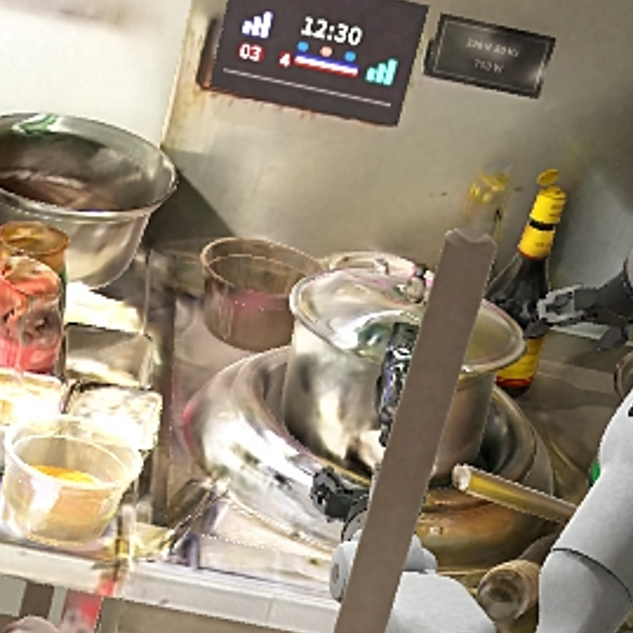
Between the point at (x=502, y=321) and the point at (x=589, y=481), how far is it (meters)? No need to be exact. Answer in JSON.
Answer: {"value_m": 0.2}
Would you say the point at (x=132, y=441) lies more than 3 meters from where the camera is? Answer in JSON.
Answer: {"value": true}
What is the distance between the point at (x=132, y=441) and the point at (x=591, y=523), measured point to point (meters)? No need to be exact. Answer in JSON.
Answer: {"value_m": 0.9}
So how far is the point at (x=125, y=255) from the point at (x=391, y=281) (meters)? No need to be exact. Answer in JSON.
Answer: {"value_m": 0.4}
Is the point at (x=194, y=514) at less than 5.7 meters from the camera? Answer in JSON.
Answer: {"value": true}
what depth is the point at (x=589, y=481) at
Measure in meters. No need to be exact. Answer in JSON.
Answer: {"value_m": 3.9}
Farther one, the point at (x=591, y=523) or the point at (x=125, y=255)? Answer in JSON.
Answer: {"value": "point at (x=125, y=255)"}
